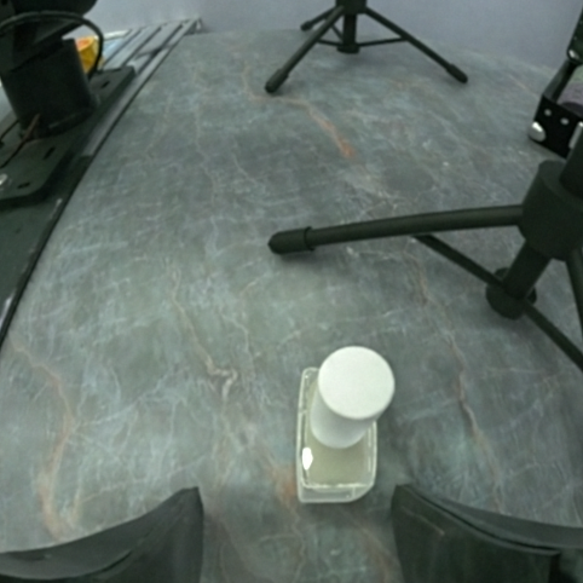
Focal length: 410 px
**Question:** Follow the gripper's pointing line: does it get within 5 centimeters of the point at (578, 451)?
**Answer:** no

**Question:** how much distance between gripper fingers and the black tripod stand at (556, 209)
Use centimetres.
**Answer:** 11.1 centimeters

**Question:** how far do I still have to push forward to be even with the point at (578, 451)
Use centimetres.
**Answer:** 1.3 centimeters

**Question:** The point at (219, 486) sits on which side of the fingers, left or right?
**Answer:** left

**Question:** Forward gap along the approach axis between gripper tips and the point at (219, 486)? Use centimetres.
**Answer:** 1.2 centimeters

